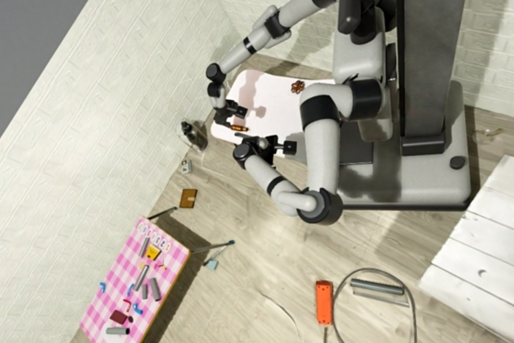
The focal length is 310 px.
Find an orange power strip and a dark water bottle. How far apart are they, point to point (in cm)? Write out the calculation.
Orange power strip: pixel (326, 317), depth: about 124.3 cm
Dark water bottle: pixel (197, 142), depth: about 183.2 cm
Offset in the image plane: about 95.5 cm
Depth offset = 183.2 - 124.3 = 58.9 cm
Straight-line distance = sqrt(offset in the image plane^2 + depth offset^2) = sqrt(95.5^2 + 58.9^2) = 112.2 cm
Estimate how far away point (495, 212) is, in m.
0.885
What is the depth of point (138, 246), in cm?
157.3
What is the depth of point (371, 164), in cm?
118.9
